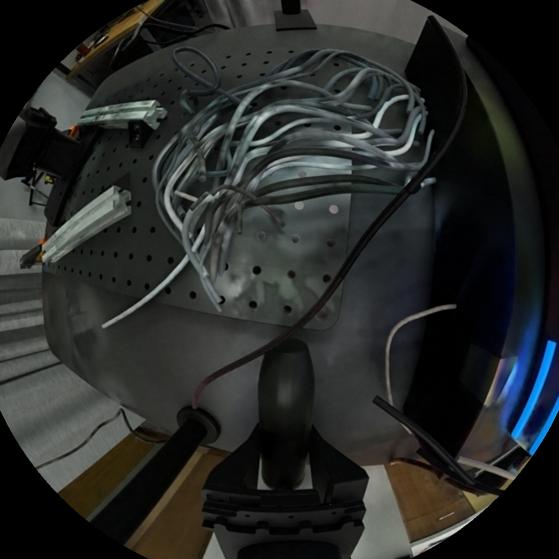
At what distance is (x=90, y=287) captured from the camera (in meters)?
0.196

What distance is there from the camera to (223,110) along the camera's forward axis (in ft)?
0.451

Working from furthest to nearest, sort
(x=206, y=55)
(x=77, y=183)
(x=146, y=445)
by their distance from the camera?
(x=146, y=445), (x=77, y=183), (x=206, y=55)

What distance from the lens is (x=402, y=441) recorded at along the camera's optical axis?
0.521 ft

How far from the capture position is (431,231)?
0.151 metres

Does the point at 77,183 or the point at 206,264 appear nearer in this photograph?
the point at 206,264

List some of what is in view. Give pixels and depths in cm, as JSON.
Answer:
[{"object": "dark cylinder", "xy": [280, 385], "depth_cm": 11.1}]

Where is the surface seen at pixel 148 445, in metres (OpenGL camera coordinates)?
(-1.007, -1.275, -1.053)

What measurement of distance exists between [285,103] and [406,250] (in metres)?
0.149

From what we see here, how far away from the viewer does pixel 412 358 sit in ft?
0.514

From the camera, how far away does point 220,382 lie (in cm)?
17.8

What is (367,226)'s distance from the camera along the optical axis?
159mm

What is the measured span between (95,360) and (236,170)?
30.1cm

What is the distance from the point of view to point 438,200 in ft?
0.455

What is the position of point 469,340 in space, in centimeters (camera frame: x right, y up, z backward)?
(12.2, -3.9, -9.4)

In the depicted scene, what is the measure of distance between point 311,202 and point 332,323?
0.089 meters

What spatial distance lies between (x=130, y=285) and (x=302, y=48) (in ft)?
1.056

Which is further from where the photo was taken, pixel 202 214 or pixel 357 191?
pixel 202 214
